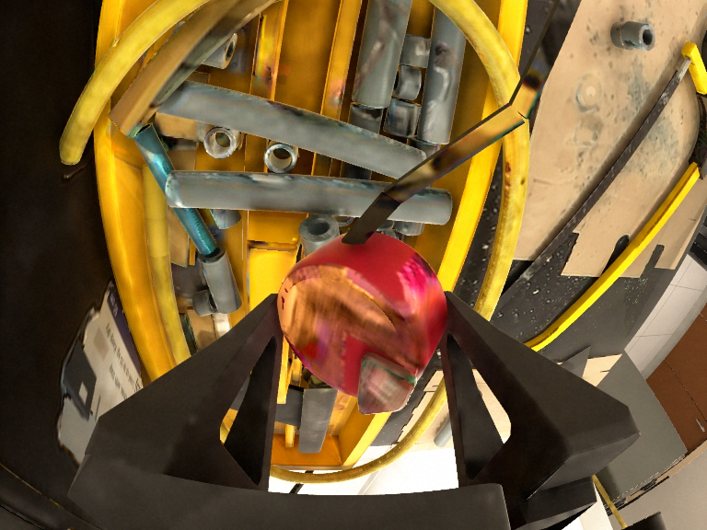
[request] how much left or right till im lined up with the yellow hacksaw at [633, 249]
[reply] About 0.266 m right, I think.
[request] Lateral shift needed to align the end effector with the yellow hose at [144, 32]?
[reply] Roughly 0.083 m left for the yellow hose at [144, 32].
[request] Distance the end effector must still advance to draw level with the yellow hacksaw?
[reply] About 0.119 m along the axis.
[request] What is the remaining forward travel for the fingers to reach the yellow hose at [144, 32]?
[reply] Approximately 0.042 m.
